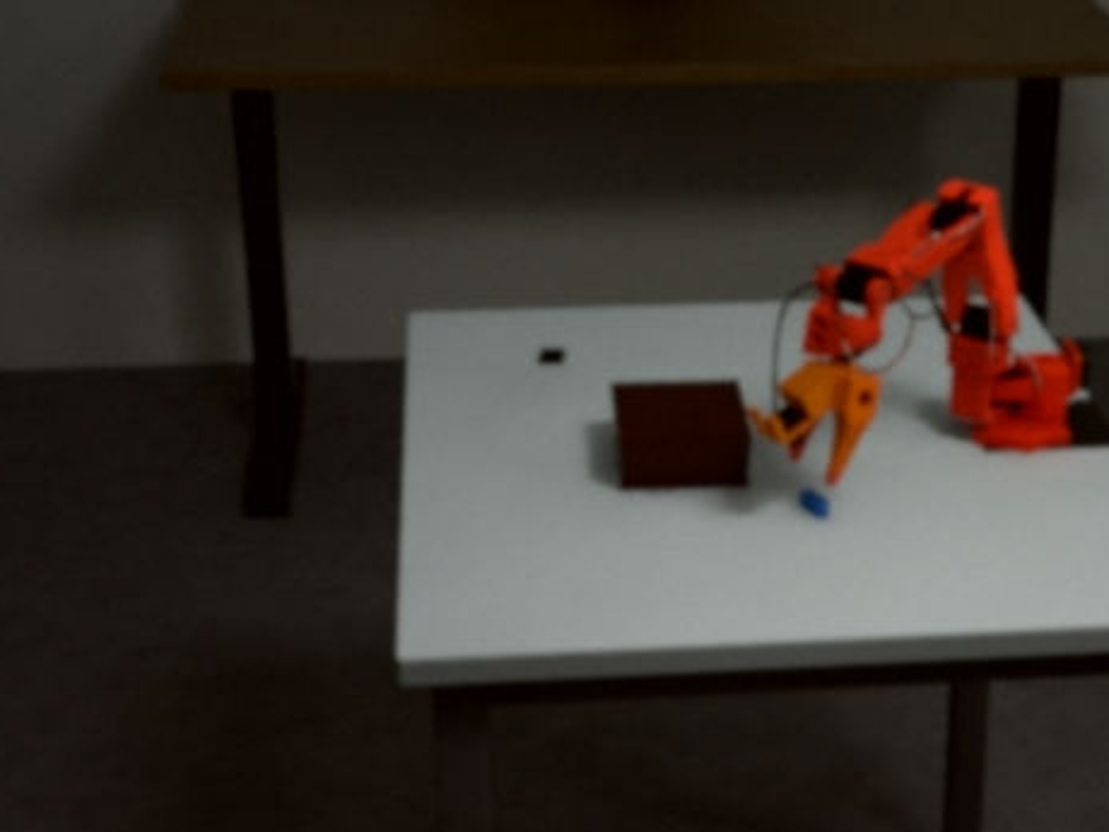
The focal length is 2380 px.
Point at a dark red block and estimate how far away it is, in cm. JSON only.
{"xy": [690, 449], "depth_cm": 205.4}
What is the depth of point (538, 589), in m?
1.885
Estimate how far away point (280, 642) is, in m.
3.401
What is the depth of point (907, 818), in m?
2.998
